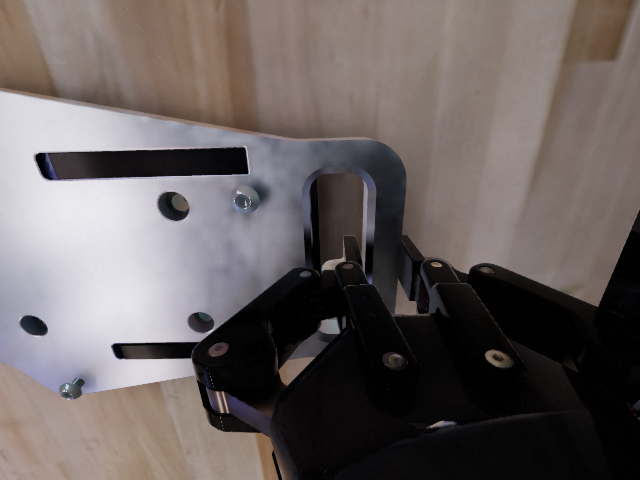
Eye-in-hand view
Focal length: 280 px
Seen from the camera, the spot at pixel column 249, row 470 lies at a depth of 10.9 inches.
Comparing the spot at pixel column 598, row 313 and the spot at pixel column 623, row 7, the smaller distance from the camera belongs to the spot at pixel column 598, row 313.
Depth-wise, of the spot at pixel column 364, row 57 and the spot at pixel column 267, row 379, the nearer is the spot at pixel column 267, row 379.
